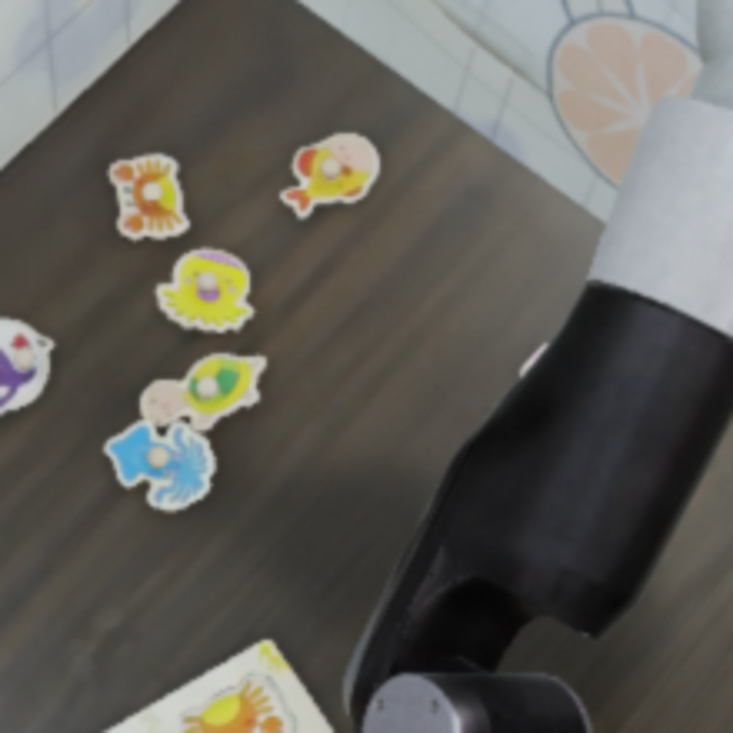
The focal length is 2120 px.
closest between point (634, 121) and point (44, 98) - point (44, 98)
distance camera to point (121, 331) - 1.26 m
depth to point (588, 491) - 0.85 m
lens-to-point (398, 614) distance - 0.89 m
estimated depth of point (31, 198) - 1.29 m
